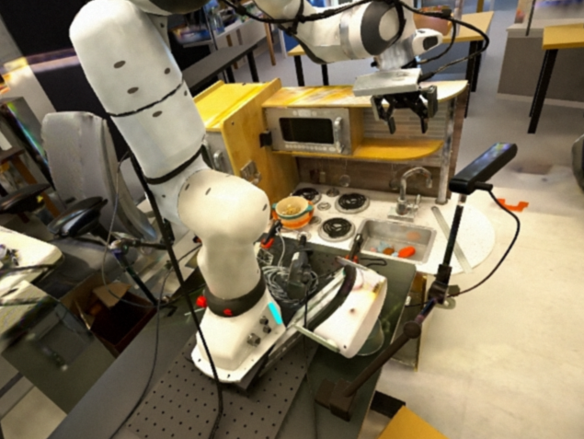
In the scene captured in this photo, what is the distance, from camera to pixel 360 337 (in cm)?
66.8

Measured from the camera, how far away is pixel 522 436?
3.896 feet

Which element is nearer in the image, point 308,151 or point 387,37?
point 387,37

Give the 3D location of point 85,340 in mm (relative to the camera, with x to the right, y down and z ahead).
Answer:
(-636, 371, 1035)

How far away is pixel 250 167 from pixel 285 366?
2.315 ft

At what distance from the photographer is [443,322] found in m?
1.57

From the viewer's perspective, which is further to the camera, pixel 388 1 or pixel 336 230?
pixel 336 230

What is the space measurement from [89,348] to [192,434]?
0.59 meters

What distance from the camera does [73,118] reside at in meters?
1.51

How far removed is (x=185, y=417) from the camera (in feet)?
2.26

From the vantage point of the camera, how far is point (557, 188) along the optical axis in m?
2.14

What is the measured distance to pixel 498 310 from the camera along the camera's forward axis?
1.57 m

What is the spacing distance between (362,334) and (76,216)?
1.22 meters

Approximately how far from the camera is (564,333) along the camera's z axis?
1.45 metres

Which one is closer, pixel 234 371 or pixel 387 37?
pixel 387 37

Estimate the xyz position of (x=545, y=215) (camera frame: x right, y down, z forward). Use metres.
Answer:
(1.358, -0.016, 1.980)

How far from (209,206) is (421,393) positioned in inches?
48.64
